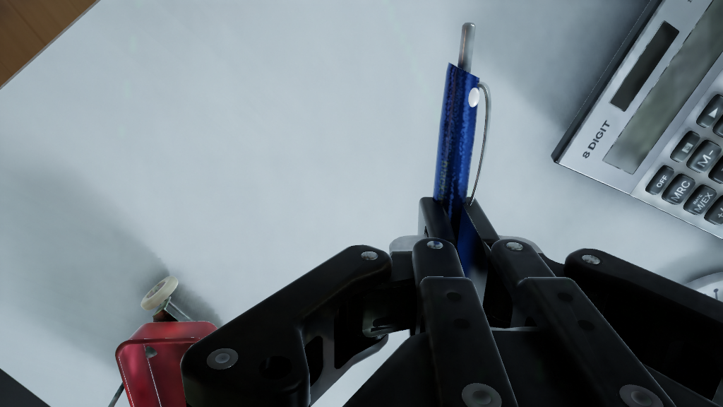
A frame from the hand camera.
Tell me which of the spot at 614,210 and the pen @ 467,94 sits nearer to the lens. the pen @ 467,94
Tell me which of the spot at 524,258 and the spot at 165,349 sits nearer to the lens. the spot at 524,258
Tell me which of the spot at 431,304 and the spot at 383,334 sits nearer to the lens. the spot at 431,304
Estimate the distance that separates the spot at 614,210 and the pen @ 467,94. 15.0 centimeters
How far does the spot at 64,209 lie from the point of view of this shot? 23.9 centimeters
